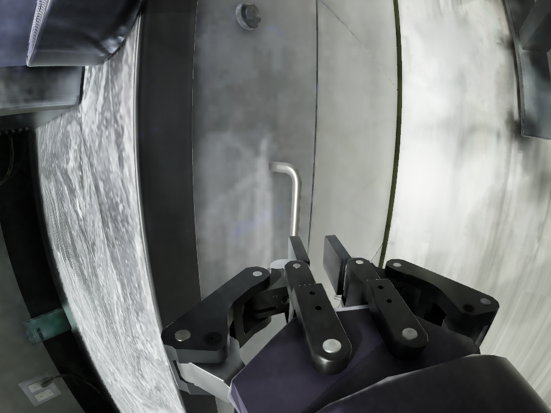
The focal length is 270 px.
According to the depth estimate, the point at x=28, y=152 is 42.4cm from the camera.
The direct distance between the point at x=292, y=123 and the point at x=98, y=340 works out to 38.3cm.
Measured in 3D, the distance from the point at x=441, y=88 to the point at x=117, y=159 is 84.4cm.
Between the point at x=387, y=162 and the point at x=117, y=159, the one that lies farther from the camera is the point at x=387, y=162.
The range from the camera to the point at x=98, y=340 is 29.5cm.
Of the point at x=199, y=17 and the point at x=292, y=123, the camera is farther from the point at x=292, y=123.
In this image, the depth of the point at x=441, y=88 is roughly 64.8cm.
